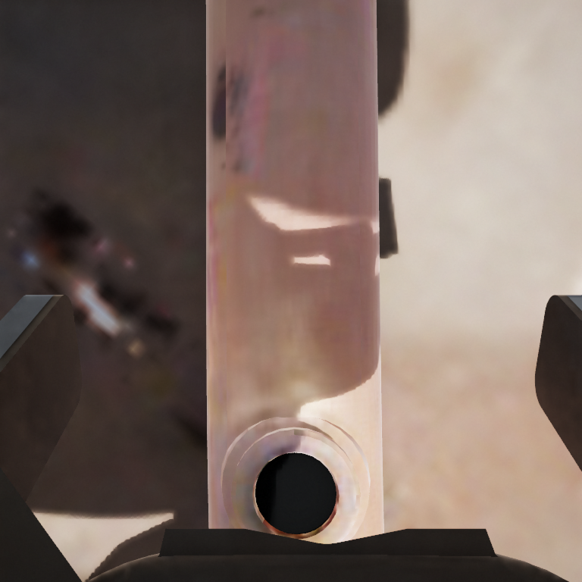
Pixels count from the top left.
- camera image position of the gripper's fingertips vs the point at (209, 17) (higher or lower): Lower.
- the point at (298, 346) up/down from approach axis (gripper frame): 11 mm down.
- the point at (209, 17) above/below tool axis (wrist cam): 55 mm up.
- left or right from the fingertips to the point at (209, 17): Left.
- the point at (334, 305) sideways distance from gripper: 6 mm to the right.
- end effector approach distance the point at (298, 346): 13 mm.
